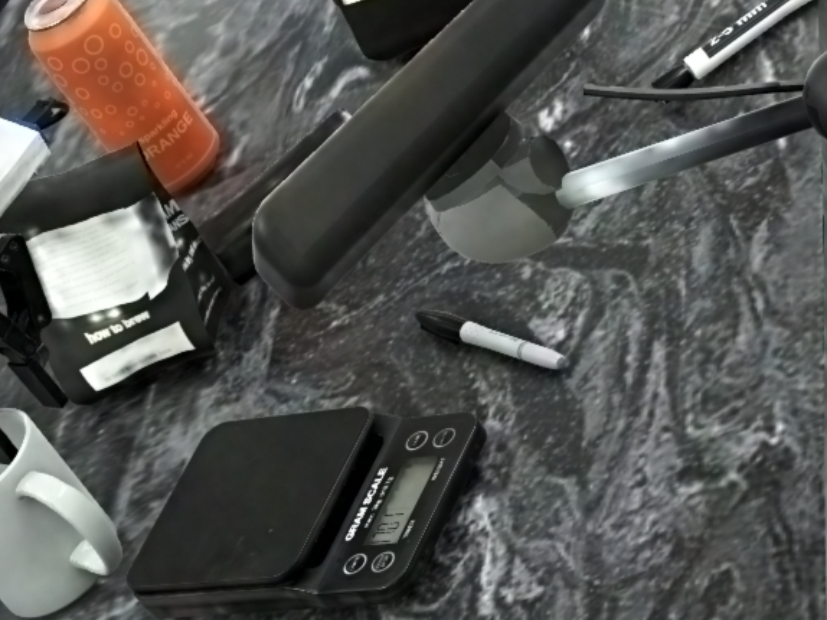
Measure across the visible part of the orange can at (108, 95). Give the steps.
Real size ≈ 6.5 cm
Opposite edges: (82, 116), (159, 57)
Size in the image = sqrt((159 - 82)^2 + (116 - 57)^2) = 97 px
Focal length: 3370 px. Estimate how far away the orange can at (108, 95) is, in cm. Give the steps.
Depth = focal length * real size / size in the image = 3370 * 6.5 / 97 = 225.8 cm
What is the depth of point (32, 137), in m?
1.86
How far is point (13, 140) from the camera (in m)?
1.86
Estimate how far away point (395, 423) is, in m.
1.89
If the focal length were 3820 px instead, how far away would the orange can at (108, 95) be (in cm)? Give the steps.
Depth = focal length * real size / size in the image = 3820 * 6.5 / 97 = 256.0 cm
